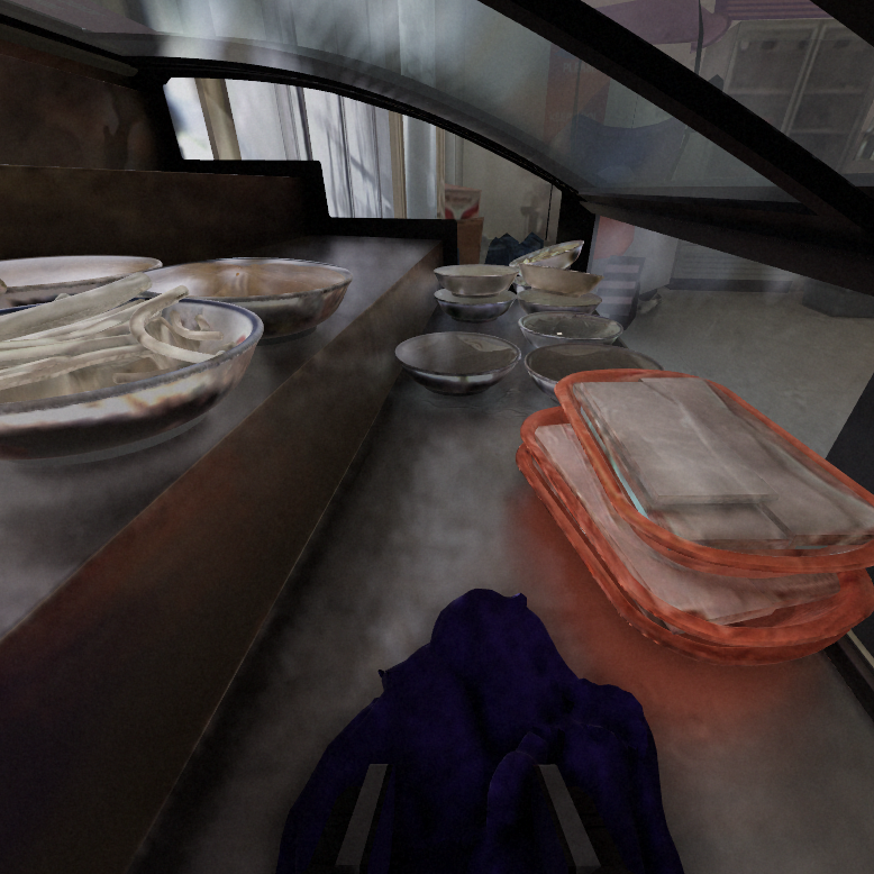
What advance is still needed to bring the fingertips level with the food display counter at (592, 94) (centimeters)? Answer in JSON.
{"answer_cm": 7.0}
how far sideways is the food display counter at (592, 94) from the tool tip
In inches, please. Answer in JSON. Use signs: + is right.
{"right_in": 2.8}
